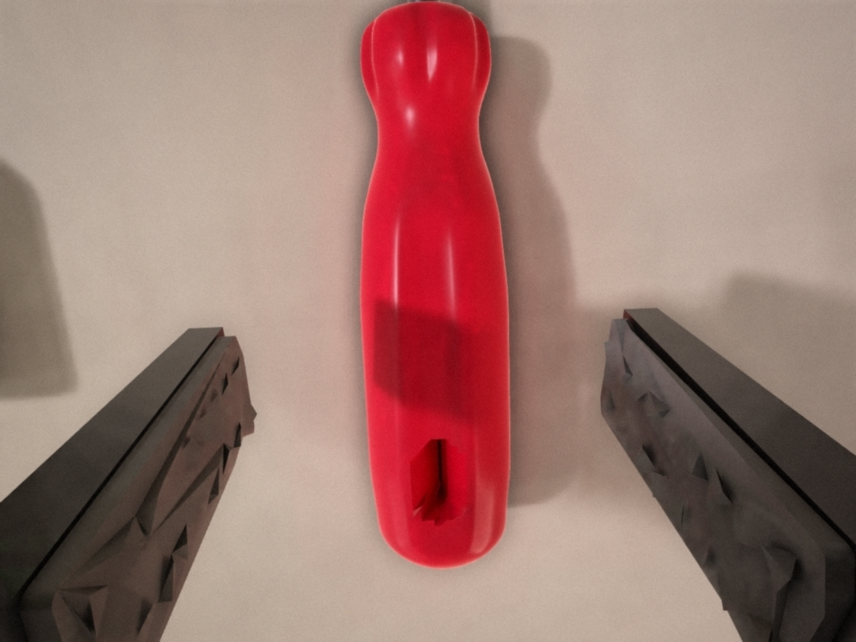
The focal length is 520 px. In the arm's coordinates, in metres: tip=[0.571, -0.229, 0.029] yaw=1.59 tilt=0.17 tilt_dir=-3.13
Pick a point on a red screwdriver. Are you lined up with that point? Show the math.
Red screwdriver: pixel (439, 366)
Spot straight below the gripper: (423, 331)
Gap right in the image: about 0.003 m
Gap up in the image: about -0.006 m
Image right, in the arm's axes = (cos(yaw), sin(yaw)) = (cos(1.59), sin(1.59)) = (-0.019, 1.000)
Image up, in the arm's axes = (-sin(yaw), cos(yaw)) = (-1.000, -0.019)
Move = gap right * image right + gap up * image up = 0.003 * (-0.019, 1.000) + (-0.006) * (-1.000, -0.019) = (0.006, 0.003) m
Goal = tip + move = (0.571, -0.229) + (0.006, 0.003) = (0.577, -0.226) m
Distance to move = sqrt(0.006^2 + 0.003^2) = 0.007 m
Lined up (within 0.02 m)? 0.007 < 0.02, so yes
